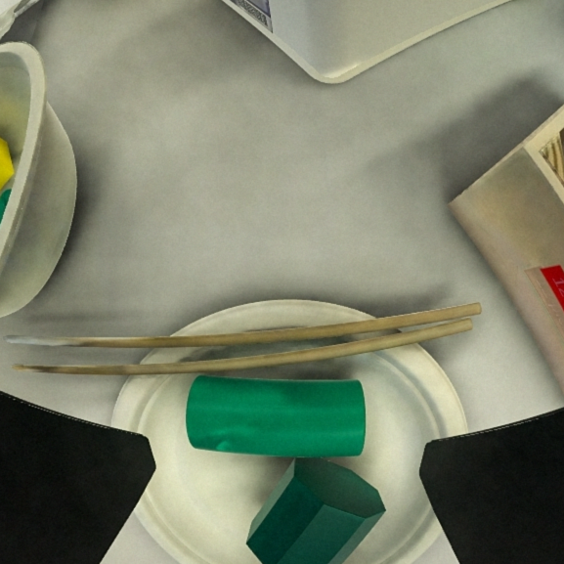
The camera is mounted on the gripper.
(1) distance camera the spot at pixel (252, 85)
Measure in cm.
Solution: 14.4 cm
(2) Find the distance between the wooden chopstick seen at (113, 369) and the green block seen at (282, 534). Measure in cm.
Solution: 8.6 cm
(3) How far away from the viewer does the green block seen at (282, 534) sit in cm?
Solution: 9.3 cm
(4) Judge whether the wooden chopstick seen at (113, 369) lies more than 6 cm away from the camera. Reply YES or NO.
Solution: YES
